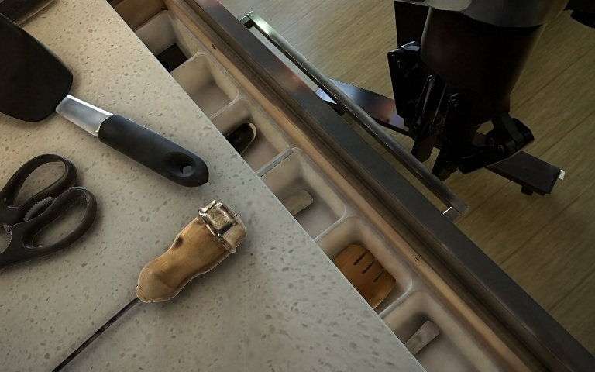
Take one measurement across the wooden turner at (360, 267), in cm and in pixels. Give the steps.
Actual size ≈ 5.8 cm
Opposite edges: (344, 250), (385, 295)
Apparent size = sqrt((385 - 344)^2 + (295 - 250)^2) = 61 px
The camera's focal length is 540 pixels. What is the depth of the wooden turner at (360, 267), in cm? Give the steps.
Depth = focal length * actual size / apparent size = 540 * 5.8 / 61 = 51.3 cm
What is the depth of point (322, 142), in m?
0.498
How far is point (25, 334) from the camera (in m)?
0.395
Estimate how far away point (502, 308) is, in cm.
37.6
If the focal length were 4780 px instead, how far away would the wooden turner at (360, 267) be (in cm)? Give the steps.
Depth = focal length * actual size / apparent size = 4780 * 5.8 / 61 = 454.5 cm
